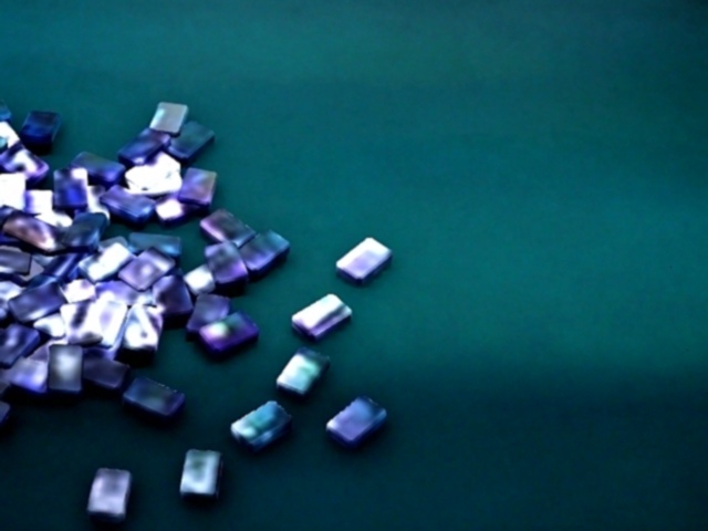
Query: am i right that point (388, 526) is further from camera than point (402, 59)
Write 1 for yes and 0 for no.
Result: 0
Query: am i right that point (658, 2) is further from camera than point (134, 339)
Write 1 for yes and 0 for no.
Result: 1
Query: am i right that point (270, 72) is further from camera than point (276, 516)
Write 1 for yes and 0 for no.
Result: 1
Query: What is the depth value of point (635, 305)?
Result: 57.1 centimeters
